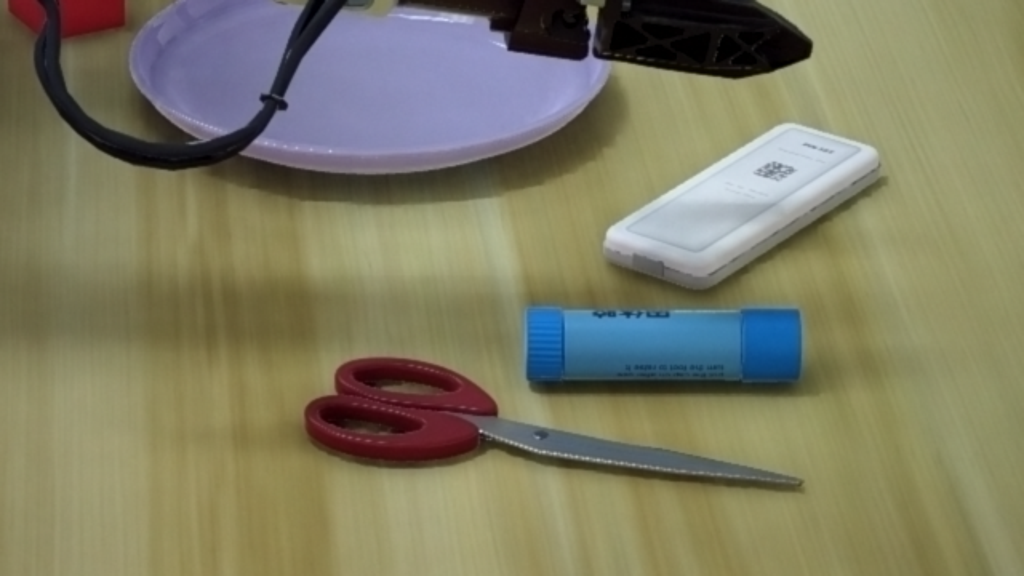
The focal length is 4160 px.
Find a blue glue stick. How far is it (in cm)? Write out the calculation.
Location: (607, 340)
Endpoints: (524, 344), (801, 344)
Size in pixels = 801 - 524 = 277 px
True size ~ 9.8 cm
Distance from the camera = focal length * true size / size in pixels = 4160 * 9.8 / 277 = 147.2 cm
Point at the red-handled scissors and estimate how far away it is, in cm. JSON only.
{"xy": [476, 412], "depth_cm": 145.1}
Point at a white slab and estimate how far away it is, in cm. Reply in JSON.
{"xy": [818, 167], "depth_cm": 162.4}
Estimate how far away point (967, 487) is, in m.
1.42
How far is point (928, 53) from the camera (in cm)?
175.8
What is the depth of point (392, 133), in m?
1.67
